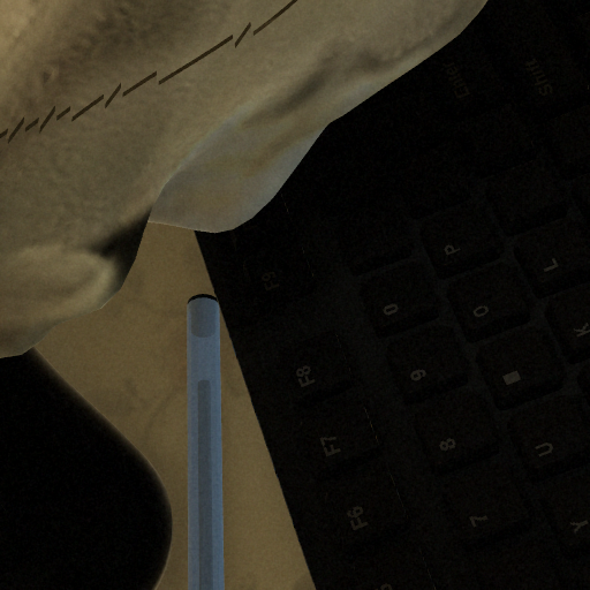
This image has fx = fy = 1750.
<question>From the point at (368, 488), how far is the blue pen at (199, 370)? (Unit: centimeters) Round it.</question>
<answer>About 7 cm.</answer>
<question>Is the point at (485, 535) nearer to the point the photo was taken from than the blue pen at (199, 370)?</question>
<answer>Yes.</answer>
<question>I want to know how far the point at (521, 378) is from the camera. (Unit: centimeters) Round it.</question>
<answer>About 36 cm.</answer>
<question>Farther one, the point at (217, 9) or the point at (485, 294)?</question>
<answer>The point at (485, 294).</answer>
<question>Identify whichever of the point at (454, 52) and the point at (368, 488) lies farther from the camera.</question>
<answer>The point at (454, 52).</answer>
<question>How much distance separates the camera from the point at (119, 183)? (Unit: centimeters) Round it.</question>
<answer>About 33 cm.</answer>
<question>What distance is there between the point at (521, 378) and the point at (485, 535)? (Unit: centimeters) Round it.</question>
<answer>About 4 cm.</answer>
